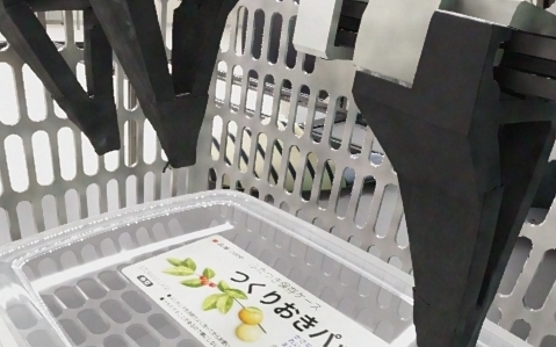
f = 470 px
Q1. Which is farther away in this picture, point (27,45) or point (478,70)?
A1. Point (27,45), it's more distant.

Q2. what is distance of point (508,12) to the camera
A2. It's 77 millimetres away.

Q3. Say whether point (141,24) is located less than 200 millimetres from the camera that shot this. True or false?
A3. true

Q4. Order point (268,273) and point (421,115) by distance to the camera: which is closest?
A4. Closer: point (421,115)

